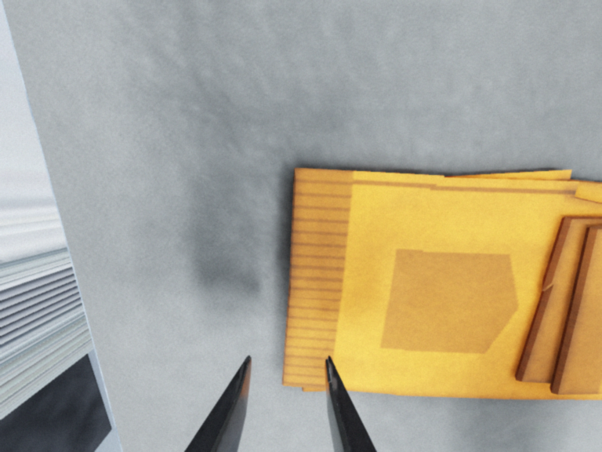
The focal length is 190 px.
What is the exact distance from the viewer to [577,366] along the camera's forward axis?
0.11 metres

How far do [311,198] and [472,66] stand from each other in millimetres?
110

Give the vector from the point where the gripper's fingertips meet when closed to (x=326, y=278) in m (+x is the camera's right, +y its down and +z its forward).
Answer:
(0.021, -0.039, 0.015)

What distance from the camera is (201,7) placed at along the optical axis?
97mm

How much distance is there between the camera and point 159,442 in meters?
0.15

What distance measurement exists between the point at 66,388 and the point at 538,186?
169.3 cm

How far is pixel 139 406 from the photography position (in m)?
0.14

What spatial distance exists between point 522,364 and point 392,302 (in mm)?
95

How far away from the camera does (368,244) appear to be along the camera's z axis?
0.11 metres

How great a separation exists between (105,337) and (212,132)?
0.16 metres

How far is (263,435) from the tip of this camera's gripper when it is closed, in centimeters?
10.7

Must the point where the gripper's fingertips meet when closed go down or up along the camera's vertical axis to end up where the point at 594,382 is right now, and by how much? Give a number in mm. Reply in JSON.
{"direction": "down", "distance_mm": 25}

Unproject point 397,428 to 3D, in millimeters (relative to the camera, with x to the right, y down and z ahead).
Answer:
(74, 156, 147)

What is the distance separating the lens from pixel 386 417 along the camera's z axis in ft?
0.48

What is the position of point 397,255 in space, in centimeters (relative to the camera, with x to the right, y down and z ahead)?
(5.6, 1.7, 11.0)

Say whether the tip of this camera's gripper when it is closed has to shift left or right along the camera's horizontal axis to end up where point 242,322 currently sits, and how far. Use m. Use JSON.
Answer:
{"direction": "left", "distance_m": 0.034}

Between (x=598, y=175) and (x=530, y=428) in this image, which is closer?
(x=598, y=175)

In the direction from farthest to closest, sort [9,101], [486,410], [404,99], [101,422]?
[101,422], [9,101], [486,410], [404,99]

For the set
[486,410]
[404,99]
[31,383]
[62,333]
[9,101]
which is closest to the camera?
[404,99]

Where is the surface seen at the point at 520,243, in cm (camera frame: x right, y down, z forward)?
(12.5, 1.0, 10.9)

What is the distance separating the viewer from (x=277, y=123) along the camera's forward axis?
0.11 m

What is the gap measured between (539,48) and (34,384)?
1.20m

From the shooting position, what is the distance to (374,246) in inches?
4.30

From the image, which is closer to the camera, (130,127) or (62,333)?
(130,127)

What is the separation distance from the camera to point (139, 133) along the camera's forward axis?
108mm

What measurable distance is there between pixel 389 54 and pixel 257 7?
0.235 ft

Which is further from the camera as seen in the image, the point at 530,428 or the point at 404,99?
the point at 530,428
